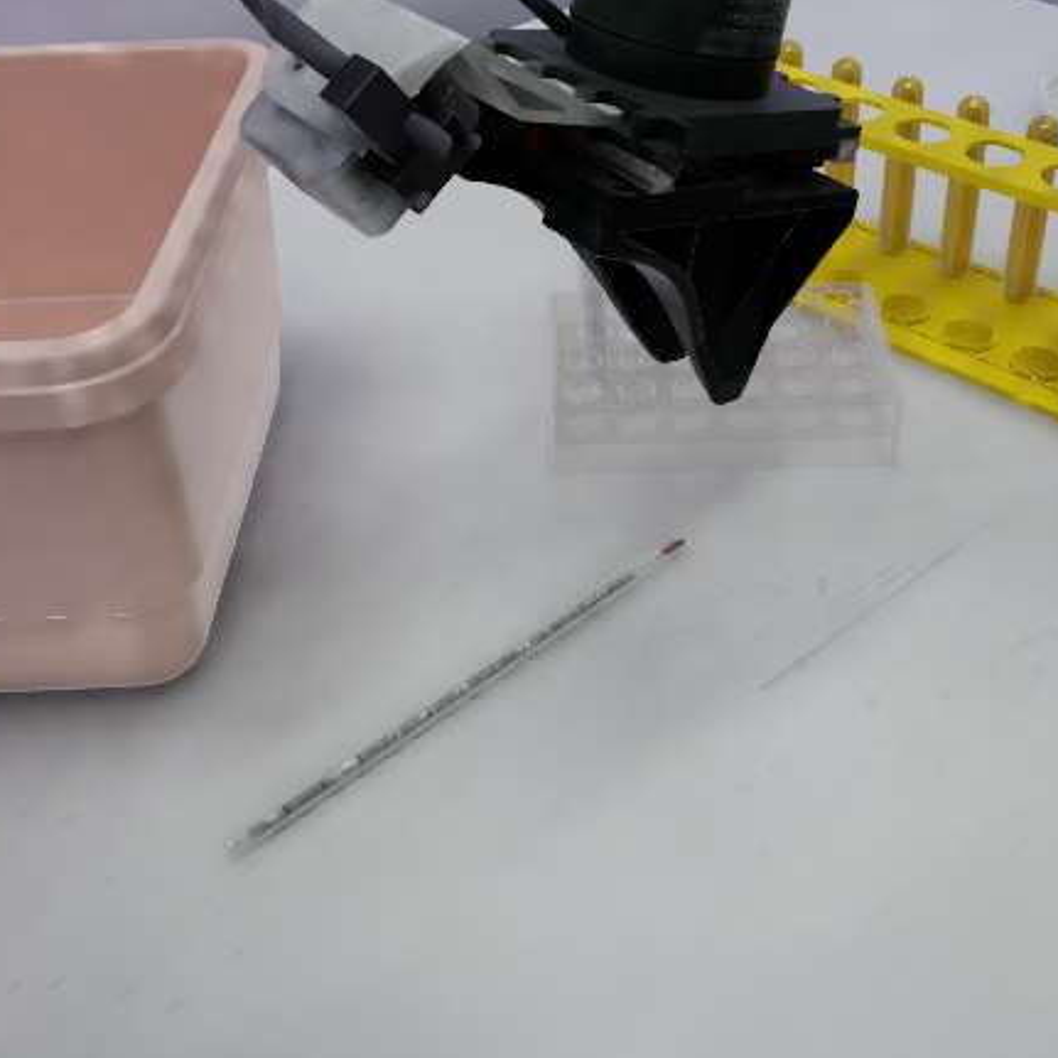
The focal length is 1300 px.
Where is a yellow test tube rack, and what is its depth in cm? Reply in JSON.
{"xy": [1029, 335], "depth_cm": 55.2}
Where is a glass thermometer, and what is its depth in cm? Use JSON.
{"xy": [543, 632], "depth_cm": 42.6}
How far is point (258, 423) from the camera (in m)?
0.498
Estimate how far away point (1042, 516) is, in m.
0.469
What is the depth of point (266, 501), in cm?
49.4
